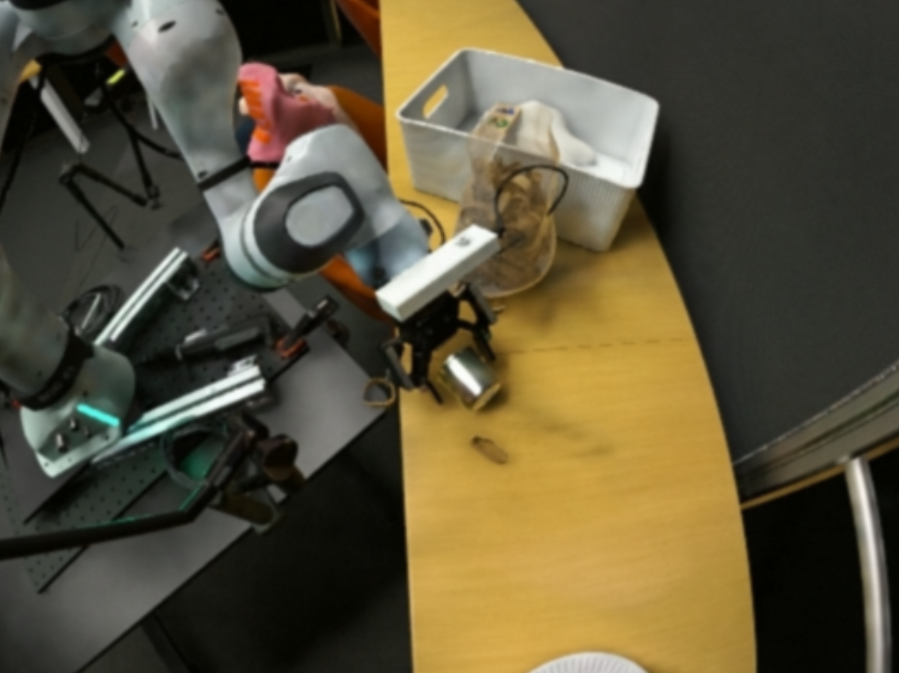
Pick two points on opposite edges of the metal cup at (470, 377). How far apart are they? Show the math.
Physical size ≈ 5.6 cm
Edge pixels: (453, 395), (485, 363)
Size in pixels = √((485 - 453)² + (395 - 363)²) = 45 px
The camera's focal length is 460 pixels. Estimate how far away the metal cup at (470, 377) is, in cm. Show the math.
Depth = focal length × physical size / size in pixels = 460 × 5.6 / 45 = 57.2 cm
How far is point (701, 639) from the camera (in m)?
0.435
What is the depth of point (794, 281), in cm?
41.6
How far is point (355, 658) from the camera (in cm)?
111.6
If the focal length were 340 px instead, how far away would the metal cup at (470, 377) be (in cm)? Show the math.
Depth = focal length × physical size / size in pixels = 340 × 5.6 / 45 = 42.3 cm
